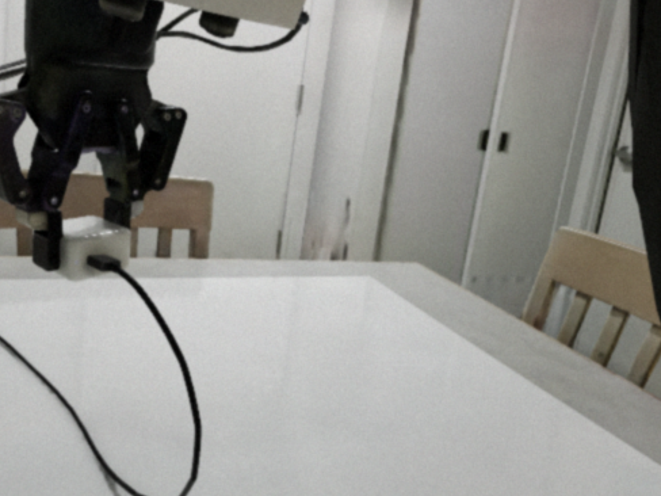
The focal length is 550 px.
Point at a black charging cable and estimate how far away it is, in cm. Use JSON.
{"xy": [182, 366], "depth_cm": 29.6}
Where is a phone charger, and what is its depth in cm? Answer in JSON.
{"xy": [84, 240], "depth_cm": 32.7}
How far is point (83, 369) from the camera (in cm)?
57.1
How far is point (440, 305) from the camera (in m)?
0.91
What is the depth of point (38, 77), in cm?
30.1
